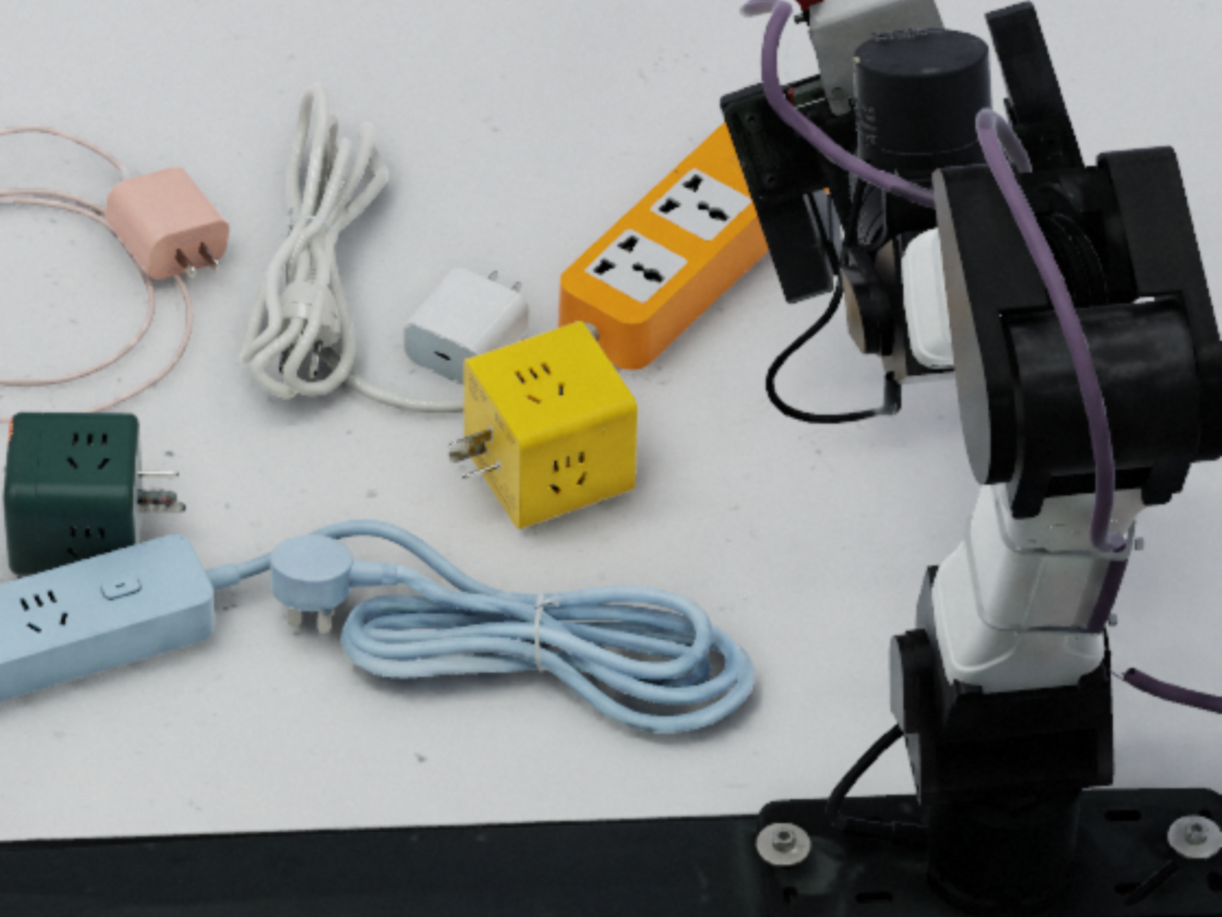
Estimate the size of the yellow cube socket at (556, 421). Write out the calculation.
Physical span ≈ 9.0 cm
Opposite edges: (449, 459), (632, 396)
Apparent span = √((632 - 449)² + (459 - 396)²) = 194 px
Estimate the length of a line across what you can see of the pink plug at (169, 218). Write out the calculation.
Physical span ≈ 4.4 cm
Opposite edges: (129, 251), (202, 192)
Apparent span = √((202 - 129)² + (251 - 192)²) = 94 px
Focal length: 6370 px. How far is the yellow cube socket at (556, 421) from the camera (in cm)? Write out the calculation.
Distance = focal length × physical span / apparent span = 6370 × 9.0 / 194 = 295.5 cm
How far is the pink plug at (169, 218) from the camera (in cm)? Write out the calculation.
Distance = focal length × physical span / apparent span = 6370 × 4.4 / 94 = 298.2 cm
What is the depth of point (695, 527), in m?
2.859
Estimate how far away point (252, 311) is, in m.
2.927
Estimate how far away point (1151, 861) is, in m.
2.699
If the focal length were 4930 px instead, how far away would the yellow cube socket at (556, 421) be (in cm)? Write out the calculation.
Distance = focal length × physical span / apparent span = 4930 × 9.0 / 194 = 228.7 cm
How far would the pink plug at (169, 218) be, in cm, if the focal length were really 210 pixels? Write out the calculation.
Distance = focal length × physical span / apparent span = 210 × 4.4 / 94 = 9.8 cm
